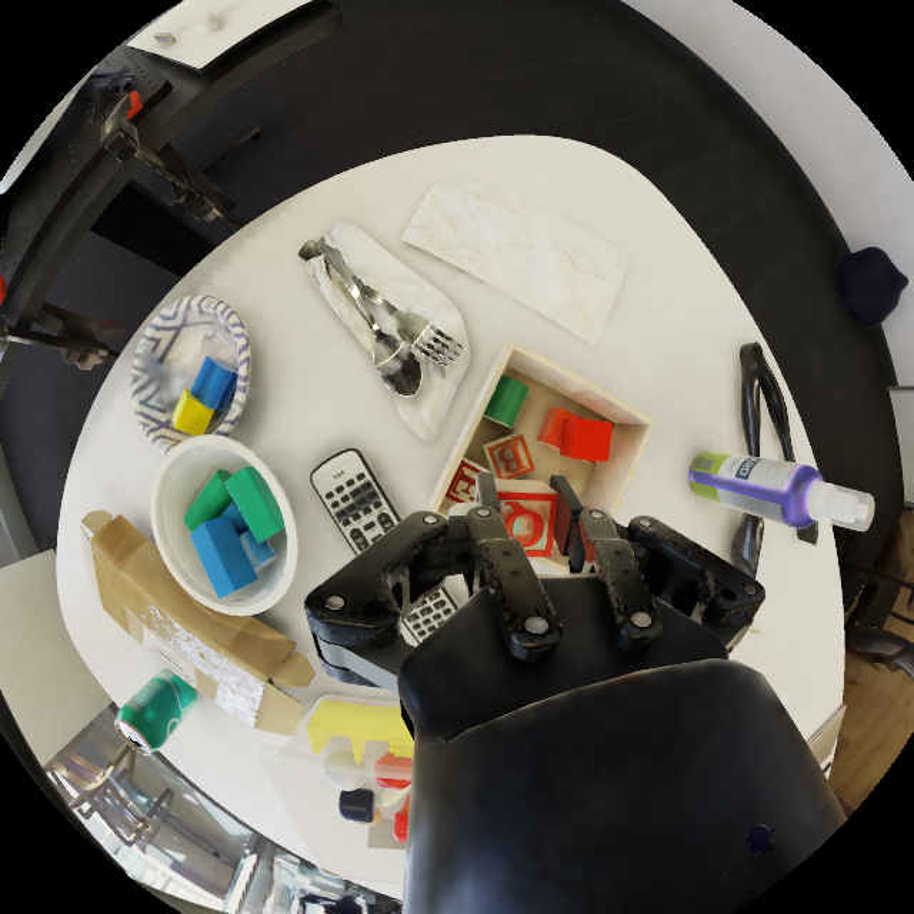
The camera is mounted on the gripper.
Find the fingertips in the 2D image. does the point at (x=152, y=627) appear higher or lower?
lower
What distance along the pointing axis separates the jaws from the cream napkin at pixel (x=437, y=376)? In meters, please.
roughly 0.149 meters
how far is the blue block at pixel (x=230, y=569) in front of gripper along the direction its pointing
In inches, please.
roughly 1.6 inches
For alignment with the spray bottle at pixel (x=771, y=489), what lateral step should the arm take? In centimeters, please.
right: 20.6 centimeters
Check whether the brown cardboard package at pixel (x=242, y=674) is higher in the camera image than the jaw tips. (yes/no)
no
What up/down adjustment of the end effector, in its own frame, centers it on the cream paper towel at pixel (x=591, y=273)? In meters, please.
up: 0.129 meters
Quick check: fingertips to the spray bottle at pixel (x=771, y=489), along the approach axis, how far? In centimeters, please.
roughly 2.7 centimeters
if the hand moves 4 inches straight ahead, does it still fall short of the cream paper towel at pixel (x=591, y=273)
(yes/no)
yes
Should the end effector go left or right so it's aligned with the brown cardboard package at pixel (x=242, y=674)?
left
